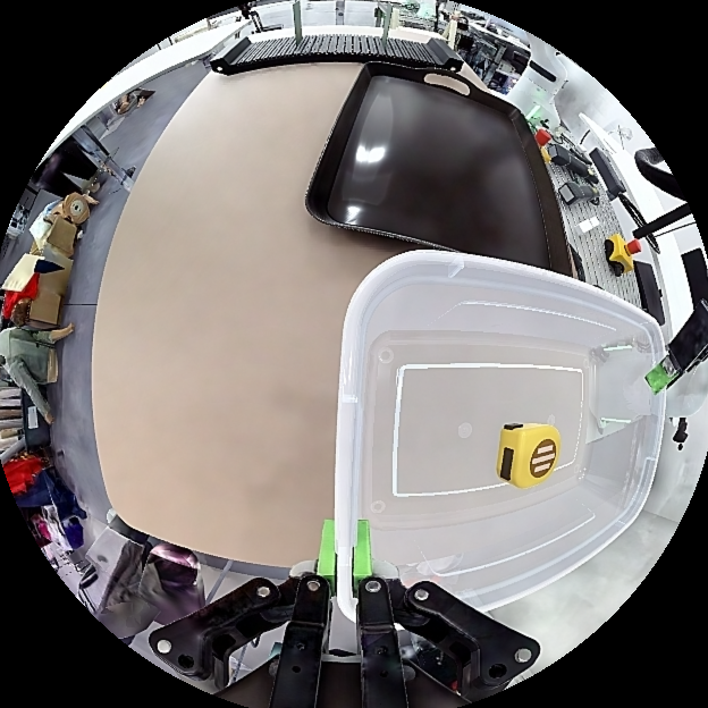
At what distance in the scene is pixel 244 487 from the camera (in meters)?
0.188

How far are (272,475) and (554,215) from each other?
417mm

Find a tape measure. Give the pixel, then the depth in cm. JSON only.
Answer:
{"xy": [529, 443], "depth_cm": 16.6}

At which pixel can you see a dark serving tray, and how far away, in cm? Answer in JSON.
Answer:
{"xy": [504, 188], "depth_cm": 22.2}

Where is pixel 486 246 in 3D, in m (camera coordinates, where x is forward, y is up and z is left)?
(0.212, 0.106, -0.131)

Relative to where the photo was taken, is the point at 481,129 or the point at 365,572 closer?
the point at 365,572

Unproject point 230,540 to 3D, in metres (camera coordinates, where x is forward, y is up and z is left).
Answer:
(0.181, -0.184, 0.121)

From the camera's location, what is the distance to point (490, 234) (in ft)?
0.701

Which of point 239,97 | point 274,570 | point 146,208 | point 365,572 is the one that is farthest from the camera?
point 274,570

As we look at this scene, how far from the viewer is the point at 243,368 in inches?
7.74

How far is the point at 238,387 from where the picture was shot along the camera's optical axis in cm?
19.5

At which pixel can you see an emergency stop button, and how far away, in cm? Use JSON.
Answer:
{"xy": [616, 244], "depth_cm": 34.1}

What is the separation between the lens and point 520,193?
224 millimetres

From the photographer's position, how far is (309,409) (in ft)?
0.647

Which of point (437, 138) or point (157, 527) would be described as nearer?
point (157, 527)

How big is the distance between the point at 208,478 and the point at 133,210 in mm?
337

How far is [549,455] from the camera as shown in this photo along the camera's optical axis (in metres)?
0.165

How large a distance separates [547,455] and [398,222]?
0.818 feet

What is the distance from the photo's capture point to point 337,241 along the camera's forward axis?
21.0 centimetres

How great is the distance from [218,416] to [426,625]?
0.207 metres
